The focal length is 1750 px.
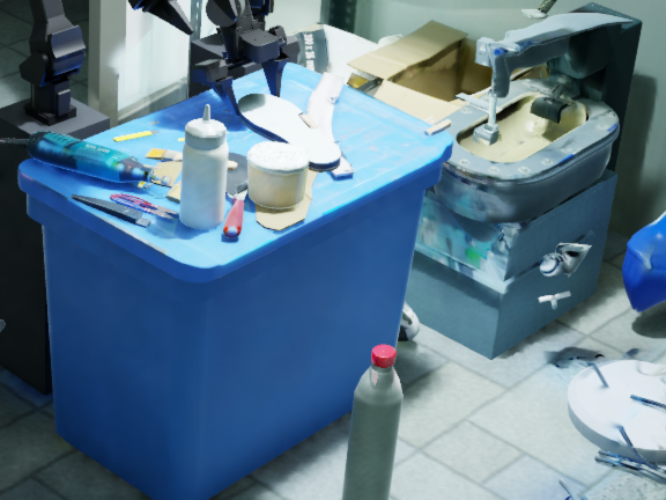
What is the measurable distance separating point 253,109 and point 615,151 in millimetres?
935

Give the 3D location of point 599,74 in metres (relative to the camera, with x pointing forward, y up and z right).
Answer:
(3.356, 0.335, 0.510)

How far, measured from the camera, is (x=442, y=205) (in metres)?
3.24

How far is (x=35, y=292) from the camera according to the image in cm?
298.9

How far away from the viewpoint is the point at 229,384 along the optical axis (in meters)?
2.76

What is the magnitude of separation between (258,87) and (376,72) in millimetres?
562

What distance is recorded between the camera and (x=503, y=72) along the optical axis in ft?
10.03

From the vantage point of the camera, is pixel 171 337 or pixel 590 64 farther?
pixel 590 64

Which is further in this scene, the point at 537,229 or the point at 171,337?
the point at 537,229

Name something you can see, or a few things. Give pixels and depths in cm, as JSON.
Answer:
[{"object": "white plastic glue bottle", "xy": [195, 197], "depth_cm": 258.9}]

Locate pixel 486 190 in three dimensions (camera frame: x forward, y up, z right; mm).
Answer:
(3122, 106, 273)

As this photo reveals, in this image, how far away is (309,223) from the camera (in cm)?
268.1

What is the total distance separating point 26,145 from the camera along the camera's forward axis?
2752 mm

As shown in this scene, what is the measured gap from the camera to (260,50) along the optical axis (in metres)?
2.82

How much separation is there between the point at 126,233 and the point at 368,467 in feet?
1.78

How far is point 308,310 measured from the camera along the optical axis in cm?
284.8

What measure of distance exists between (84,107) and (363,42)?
0.95 metres

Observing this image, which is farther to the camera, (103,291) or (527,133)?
(527,133)
